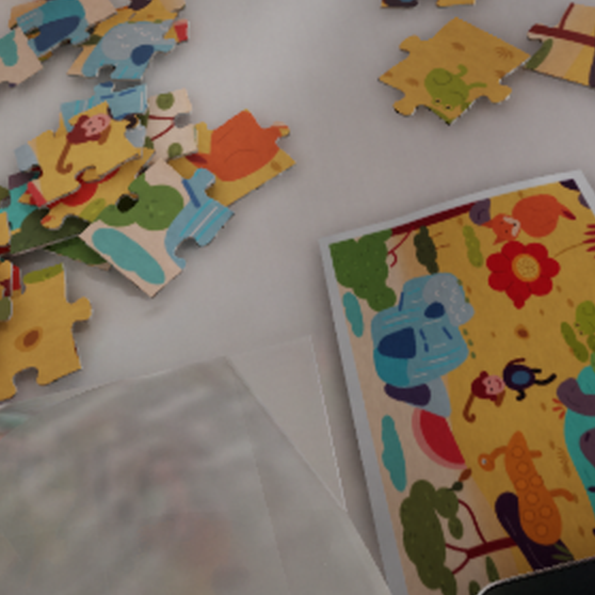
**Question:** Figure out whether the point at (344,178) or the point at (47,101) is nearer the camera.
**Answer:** The point at (344,178)

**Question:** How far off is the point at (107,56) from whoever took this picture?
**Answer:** 51.4 cm

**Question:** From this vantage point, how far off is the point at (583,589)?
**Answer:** 27.5 cm

